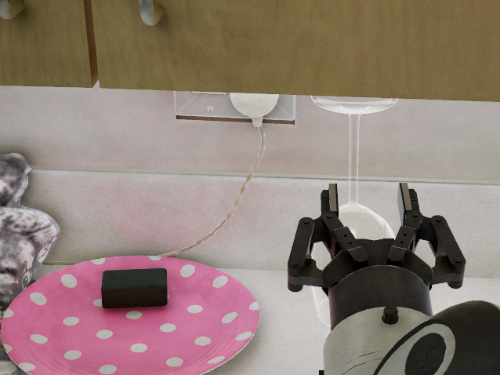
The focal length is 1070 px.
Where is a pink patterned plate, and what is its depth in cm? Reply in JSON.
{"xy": [157, 351], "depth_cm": 94.1}
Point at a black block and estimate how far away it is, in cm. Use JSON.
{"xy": [125, 282], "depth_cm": 99.9}
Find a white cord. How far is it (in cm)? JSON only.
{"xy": [262, 147], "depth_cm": 100.9}
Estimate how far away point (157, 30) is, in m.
0.61
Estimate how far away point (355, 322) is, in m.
0.73
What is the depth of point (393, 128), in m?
1.02
